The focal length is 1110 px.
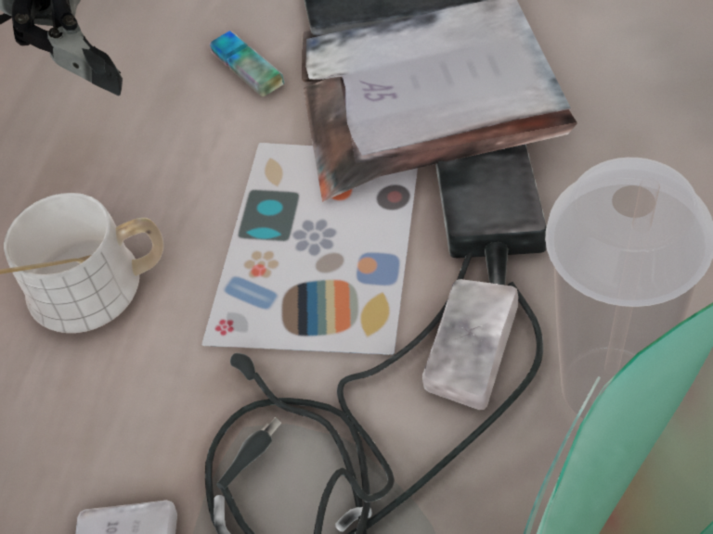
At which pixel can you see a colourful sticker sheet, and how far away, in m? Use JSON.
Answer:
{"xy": [350, 283], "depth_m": 0.848}

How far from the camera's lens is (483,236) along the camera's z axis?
83.0cm

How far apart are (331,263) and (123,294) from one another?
0.524ft

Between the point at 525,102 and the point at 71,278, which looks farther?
the point at 525,102

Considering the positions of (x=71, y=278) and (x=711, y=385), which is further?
(x=71, y=278)

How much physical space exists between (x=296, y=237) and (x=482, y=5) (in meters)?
0.291

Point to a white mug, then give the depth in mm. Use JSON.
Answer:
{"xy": [66, 226], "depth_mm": 865}

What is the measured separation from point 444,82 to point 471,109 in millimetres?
48

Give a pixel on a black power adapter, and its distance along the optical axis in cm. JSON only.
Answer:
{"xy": [498, 217], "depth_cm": 83.7}

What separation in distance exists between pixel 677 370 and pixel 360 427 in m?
0.268

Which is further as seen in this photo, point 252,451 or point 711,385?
point 252,451

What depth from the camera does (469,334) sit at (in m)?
0.810

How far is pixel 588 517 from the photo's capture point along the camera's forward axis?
61.9cm

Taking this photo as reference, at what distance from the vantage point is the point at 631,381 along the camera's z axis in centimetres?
52.6

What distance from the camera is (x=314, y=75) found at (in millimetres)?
977

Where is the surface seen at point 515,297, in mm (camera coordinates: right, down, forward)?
(114, 22, 798)

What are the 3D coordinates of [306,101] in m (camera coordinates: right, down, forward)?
(-0.043, -0.145, 0.972)

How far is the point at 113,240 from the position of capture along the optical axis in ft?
2.670

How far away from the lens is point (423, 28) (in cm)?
98.9

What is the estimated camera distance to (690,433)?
597 millimetres
